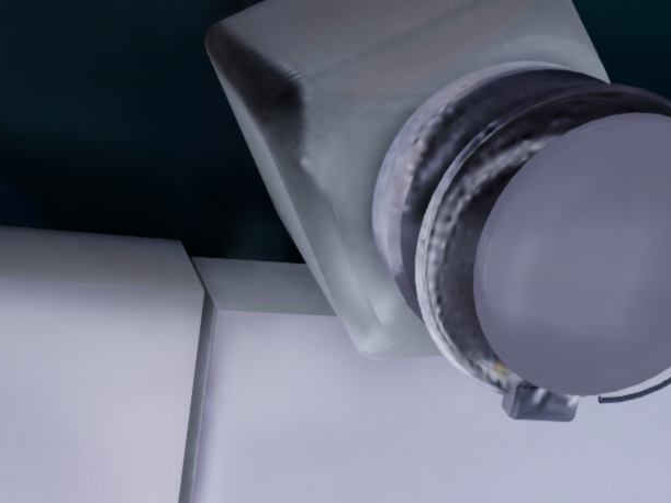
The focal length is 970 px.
I'm checking: the spot at pixel (204, 461) further than 9 centimeters from the camera?
[A] Yes
[B] No
[A]

What is the true 3D distance from the spot at pixel (313, 341) to the spot at pixel (345, 346)?
0.7 centimeters

Compute the depth of the spot at pixel (321, 134) in camera coordinates.
[A] 15.0 centimeters
[B] 8.4 centimeters
[C] 27.0 centimeters
[A]

